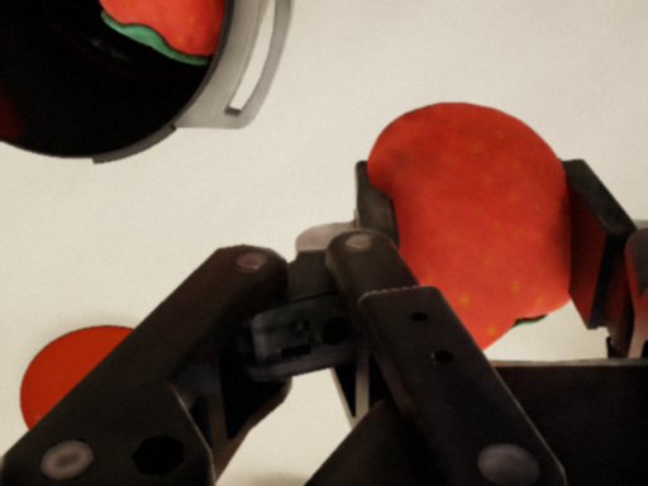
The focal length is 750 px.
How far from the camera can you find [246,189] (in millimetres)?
345

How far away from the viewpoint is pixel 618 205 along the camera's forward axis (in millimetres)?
143

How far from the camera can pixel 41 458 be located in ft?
0.274

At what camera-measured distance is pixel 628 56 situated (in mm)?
311

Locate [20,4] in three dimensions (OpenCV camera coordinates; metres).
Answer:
(-0.118, -0.093, 0.291)

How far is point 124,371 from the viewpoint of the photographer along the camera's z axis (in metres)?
0.097

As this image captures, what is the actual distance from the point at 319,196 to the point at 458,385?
0.263m

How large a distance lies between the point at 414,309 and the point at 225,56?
14.6cm

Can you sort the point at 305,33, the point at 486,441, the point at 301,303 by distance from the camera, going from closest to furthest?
1. the point at 486,441
2. the point at 301,303
3. the point at 305,33

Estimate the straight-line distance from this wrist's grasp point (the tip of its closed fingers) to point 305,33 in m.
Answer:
0.162

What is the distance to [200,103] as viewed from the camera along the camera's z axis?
0.763 ft

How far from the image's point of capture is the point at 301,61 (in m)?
0.316

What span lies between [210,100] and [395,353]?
0.156 metres

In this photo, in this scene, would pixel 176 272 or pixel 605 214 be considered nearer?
pixel 605 214

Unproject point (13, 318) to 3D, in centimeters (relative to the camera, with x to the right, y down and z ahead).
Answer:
(-16.0, 3.9, 38.5)

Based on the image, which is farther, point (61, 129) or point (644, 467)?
point (61, 129)

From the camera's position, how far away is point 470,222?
0.474ft

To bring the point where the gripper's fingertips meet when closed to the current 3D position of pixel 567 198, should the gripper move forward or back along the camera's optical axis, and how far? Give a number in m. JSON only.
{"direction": "back", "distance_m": 0.018}

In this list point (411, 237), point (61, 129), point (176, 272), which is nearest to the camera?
point (411, 237)

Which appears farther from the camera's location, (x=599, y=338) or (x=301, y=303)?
(x=599, y=338)

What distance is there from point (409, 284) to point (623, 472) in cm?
4.1

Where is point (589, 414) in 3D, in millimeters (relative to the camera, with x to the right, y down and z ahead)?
(33, 21, 92)

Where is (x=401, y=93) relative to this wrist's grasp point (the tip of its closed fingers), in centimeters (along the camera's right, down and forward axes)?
(0.1, -5.4, 14.8)

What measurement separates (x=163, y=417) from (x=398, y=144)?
80 mm

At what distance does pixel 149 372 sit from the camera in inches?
3.80

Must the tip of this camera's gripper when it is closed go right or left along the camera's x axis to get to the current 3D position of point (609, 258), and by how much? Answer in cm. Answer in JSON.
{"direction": "right", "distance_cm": 1.9}

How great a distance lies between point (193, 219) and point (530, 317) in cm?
22.2
